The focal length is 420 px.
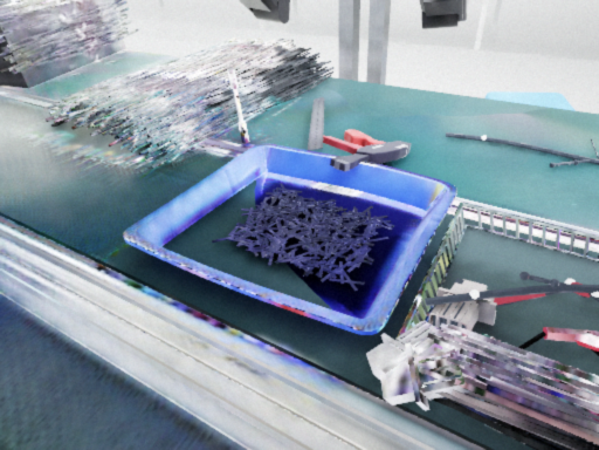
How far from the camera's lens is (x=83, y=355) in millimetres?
459

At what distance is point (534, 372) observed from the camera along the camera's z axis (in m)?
0.32

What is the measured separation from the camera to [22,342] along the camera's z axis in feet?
1.57

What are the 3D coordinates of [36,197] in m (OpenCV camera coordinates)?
(-0.454, -0.048, 0.725)

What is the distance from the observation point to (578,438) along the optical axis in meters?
0.31

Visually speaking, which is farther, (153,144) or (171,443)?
(153,144)

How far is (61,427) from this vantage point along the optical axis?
39.6 centimetres

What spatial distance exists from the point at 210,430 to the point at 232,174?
0.42 metres

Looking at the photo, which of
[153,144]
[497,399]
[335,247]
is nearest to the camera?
[497,399]

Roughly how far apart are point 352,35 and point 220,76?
0.54m

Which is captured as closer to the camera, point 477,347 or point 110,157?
point 477,347

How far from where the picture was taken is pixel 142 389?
0.42 metres

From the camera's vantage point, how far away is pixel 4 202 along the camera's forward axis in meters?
0.72

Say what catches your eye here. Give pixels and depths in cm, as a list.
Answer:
- tie offcuts (295, 203): 64.4 cm
- steel ruler (318, 143): 73.0 cm

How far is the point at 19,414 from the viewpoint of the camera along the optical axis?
0.41 m

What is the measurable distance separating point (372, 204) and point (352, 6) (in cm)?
85.6

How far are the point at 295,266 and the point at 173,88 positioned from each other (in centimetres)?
57.6

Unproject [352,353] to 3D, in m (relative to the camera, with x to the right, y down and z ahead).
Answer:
(0.056, 0.135, 0.442)
